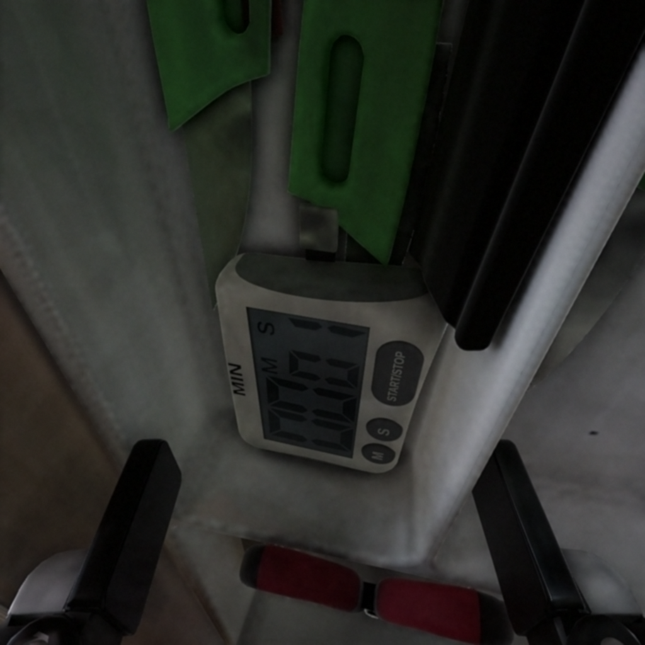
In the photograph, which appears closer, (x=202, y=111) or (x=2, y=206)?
(x=2, y=206)

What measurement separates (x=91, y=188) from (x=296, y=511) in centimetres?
11.9

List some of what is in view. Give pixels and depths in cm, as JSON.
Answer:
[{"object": "digital timer", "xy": [322, 399], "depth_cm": 12.3}, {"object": "green utensil", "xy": [353, 119], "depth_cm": 8.1}]

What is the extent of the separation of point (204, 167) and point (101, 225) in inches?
1.08

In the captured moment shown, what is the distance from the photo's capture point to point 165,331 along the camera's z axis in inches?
4.63

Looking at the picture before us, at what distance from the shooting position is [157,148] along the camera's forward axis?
0.095 m

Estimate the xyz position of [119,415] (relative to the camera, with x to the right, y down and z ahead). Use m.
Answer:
(-0.055, 0.025, 0.105)

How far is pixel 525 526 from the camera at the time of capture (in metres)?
0.083

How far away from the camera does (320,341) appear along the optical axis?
107 millimetres

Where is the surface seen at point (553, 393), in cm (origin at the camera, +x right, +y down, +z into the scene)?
(7.2, 2.2, 12.2)

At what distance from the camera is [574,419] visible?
0.127 meters

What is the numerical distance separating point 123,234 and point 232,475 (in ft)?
0.322

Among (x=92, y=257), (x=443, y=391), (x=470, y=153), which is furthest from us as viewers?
(x=443, y=391)

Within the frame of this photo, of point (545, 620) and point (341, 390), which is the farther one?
point (341, 390)

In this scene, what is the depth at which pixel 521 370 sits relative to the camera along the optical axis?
6.6 centimetres

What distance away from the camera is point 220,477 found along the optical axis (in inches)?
5.85

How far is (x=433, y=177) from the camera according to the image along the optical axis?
8.4 cm

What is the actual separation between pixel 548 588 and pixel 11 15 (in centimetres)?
13.6
